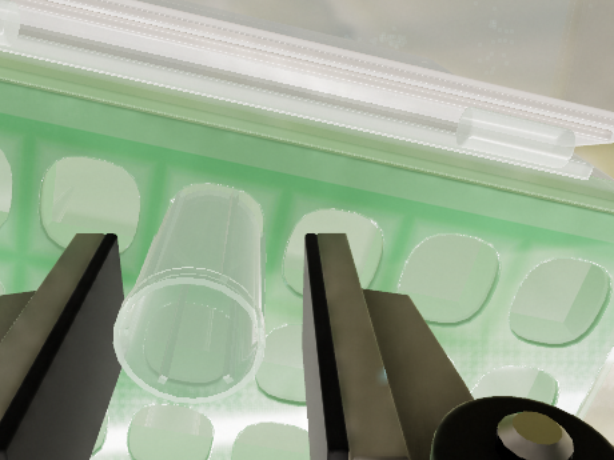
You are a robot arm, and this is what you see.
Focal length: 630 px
### What planar nudge makes the fingers point straight at the point at (594, 223), in centimeters? No need to be exact. Use signs: + is left and up.
[-5, +1]

### Would you say the end effector should go up or down, in its camera view, to point directly at the point at (184, 183)?
up

